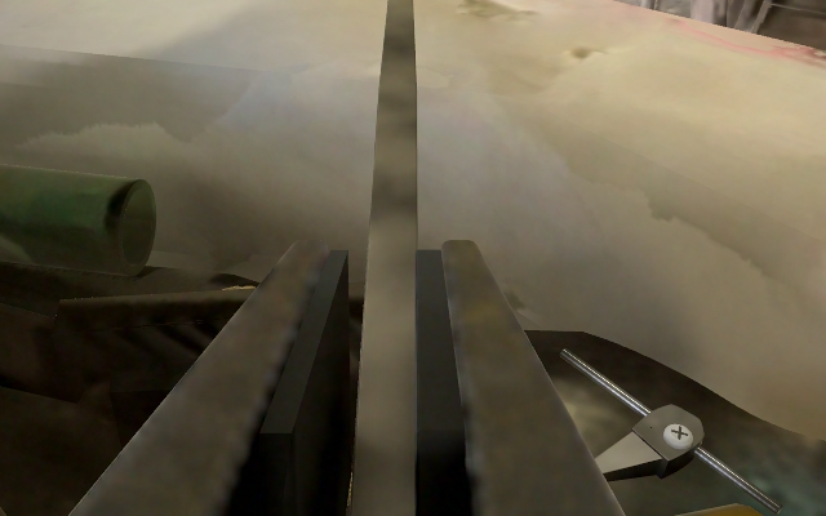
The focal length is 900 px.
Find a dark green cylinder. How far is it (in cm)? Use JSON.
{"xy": [107, 239], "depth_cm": 31.3}
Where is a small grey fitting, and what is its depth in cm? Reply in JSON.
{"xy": [673, 450], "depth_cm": 26.6}
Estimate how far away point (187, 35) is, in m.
0.343
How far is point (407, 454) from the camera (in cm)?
11.0
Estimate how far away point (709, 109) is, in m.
0.314
